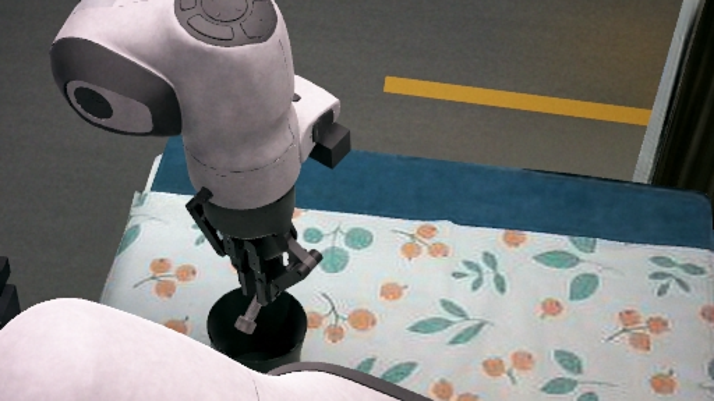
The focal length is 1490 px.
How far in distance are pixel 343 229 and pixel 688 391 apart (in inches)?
15.18

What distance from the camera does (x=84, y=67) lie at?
1053 mm

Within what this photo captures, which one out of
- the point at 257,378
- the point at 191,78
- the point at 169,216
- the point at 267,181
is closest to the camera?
the point at 257,378

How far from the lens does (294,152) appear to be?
1126mm

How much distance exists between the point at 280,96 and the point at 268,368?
0.340 m

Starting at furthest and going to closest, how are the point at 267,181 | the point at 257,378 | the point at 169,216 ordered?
the point at 169,216, the point at 267,181, the point at 257,378

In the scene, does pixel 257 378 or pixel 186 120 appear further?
pixel 186 120

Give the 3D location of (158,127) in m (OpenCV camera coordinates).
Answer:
(-0.143, -0.053, 1.069)

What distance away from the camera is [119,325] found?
26.23 inches

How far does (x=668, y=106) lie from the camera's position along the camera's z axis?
189.1 centimetres

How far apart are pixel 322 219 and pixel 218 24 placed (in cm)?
56.6

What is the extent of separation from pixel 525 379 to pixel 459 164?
0.294 meters

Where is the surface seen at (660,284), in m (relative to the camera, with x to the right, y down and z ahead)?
(0.308, 0.086, 1.513)

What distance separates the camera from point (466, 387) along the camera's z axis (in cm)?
141.5

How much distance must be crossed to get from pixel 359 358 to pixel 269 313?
0.107 m

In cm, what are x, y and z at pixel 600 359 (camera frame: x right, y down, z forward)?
(23.6, 15.5, 144.4)

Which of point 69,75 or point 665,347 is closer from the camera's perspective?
point 69,75

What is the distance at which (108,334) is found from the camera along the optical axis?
0.656 m

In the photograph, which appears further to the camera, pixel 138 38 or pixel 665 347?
pixel 665 347

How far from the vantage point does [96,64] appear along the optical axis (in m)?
1.050

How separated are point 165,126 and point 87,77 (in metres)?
0.065

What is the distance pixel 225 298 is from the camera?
4.457ft

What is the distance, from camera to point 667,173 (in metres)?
1.964
